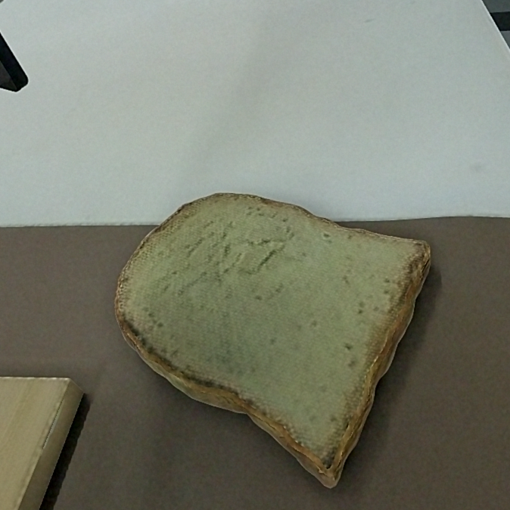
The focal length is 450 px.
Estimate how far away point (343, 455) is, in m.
0.166
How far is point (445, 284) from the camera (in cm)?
23.1
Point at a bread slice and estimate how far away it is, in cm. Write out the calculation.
Pixel: (233, 287)
Edge pixels: (217, 407), (304, 208)
Span in the image = √((304 - 217)² + (407 - 208)²) = 217 px
Actual span ≈ 10.9 cm
Distance from the camera = focal length × actual span / span in the image = 450 × 10.9 / 217 = 22.6 cm
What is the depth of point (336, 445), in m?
0.166
